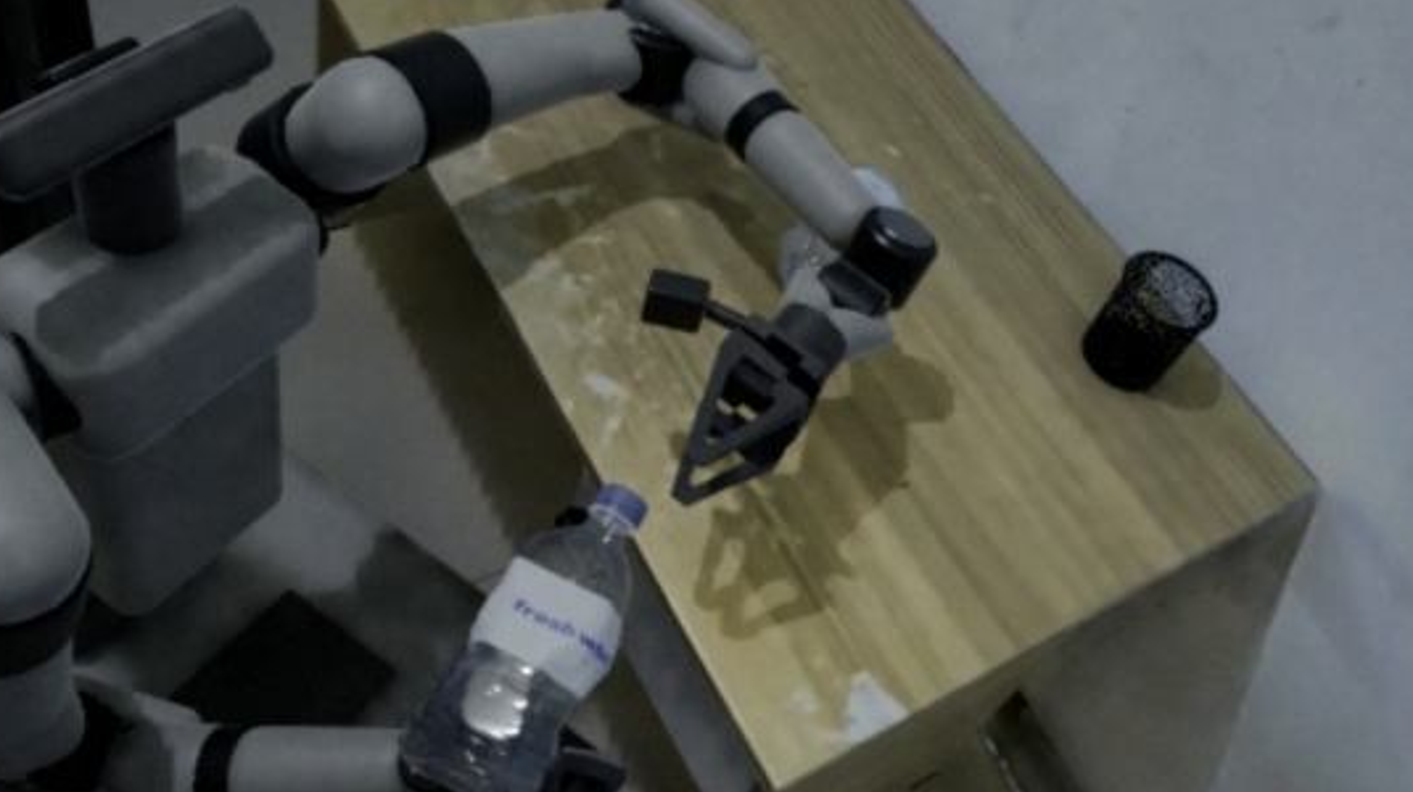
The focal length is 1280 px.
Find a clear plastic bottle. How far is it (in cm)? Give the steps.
Location: (518, 703)
Opposite edges: (452, 788), (615, 512)
Apparent span = √((615 − 452)² + (788 − 512)²) = 321 px
Physical span ≈ 17.5 cm
Depth = focal length × physical span ÷ apparent span = 1280 × 17.5 ÷ 321 = 69.8 cm
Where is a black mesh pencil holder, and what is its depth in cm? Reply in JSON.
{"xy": [1113, 357], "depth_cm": 115.9}
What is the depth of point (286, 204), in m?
0.878
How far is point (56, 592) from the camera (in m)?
0.719
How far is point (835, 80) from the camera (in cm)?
134.0
